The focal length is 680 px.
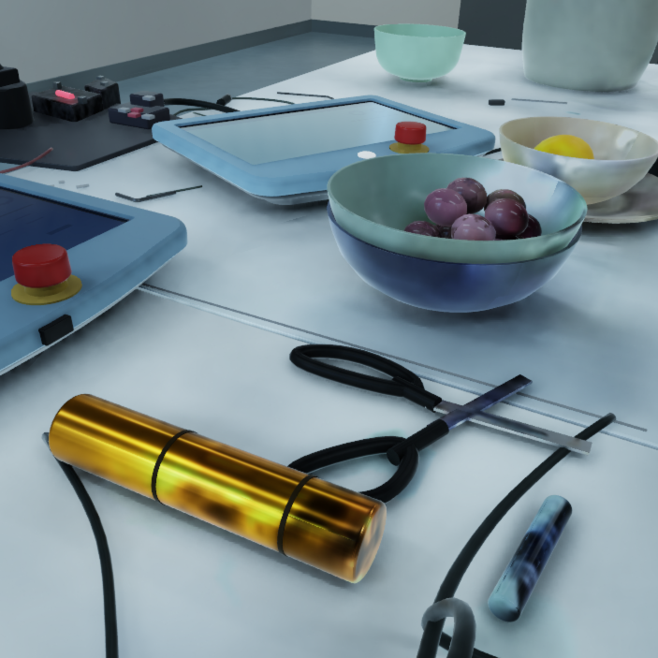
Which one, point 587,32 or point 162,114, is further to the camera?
point 587,32

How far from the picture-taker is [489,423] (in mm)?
358

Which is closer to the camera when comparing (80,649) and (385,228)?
(80,649)

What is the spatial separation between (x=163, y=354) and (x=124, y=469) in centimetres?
12.9

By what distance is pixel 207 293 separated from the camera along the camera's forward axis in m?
0.487

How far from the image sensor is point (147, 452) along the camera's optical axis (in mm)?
294

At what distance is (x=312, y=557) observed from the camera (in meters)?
0.264

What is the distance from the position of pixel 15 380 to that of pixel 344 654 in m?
0.250

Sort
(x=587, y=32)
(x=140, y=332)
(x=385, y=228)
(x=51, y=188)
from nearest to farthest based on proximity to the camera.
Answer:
(x=385, y=228) < (x=140, y=332) < (x=51, y=188) < (x=587, y=32)

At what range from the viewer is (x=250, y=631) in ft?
0.836

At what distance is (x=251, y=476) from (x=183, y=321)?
0.196 metres

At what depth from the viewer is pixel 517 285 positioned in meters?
0.421

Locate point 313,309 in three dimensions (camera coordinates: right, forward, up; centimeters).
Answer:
(-1.1, 47.1, 1.3)

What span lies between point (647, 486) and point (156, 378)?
0.268 meters

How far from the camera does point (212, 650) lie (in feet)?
0.812

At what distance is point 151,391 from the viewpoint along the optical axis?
385 millimetres

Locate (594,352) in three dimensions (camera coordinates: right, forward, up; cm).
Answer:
(17.0, 43.2, -1.5)

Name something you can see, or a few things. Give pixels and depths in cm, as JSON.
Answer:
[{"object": "cooking pot", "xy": [562, 41], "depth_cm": 109.0}, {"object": "gold cylinder", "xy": [197, 483], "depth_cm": 28.3}, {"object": "blue bowl", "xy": [491, 285], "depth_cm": 41.4}, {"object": "small cylinder", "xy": [531, 566], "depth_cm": 26.8}, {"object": "scissors", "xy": [402, 448], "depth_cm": 33.3}, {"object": "control panel", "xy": [23, 252], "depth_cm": 39.2}]
